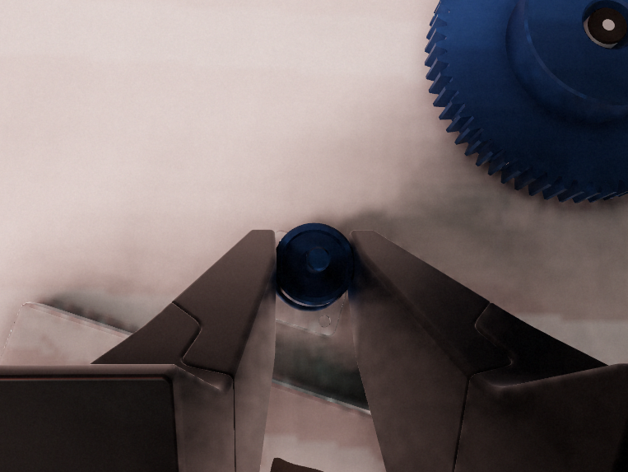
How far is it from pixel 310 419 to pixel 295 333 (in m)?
0.018

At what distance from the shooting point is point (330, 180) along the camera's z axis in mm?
139

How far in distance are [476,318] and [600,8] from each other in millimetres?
84

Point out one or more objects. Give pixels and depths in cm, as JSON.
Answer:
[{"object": "blue stepped cylinder", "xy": [327, 255], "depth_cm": 9.9}]

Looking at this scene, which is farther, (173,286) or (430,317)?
(173,286)

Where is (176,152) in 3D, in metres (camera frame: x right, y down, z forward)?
(-0.029, -0.018, 0.137)

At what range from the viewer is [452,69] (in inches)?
5.29

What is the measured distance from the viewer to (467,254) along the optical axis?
0.455 feet

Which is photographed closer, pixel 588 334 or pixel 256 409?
pixel 256 409

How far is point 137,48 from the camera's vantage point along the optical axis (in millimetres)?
141

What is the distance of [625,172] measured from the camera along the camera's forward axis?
133mm

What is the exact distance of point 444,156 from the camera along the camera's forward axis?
0.142 m

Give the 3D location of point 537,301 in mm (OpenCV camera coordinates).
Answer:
(46, 13, 138)

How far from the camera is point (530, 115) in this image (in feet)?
0.440

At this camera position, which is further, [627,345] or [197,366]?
[627,345]

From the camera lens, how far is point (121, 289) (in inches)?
5.20

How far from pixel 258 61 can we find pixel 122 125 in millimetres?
33

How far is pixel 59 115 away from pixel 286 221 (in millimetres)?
54
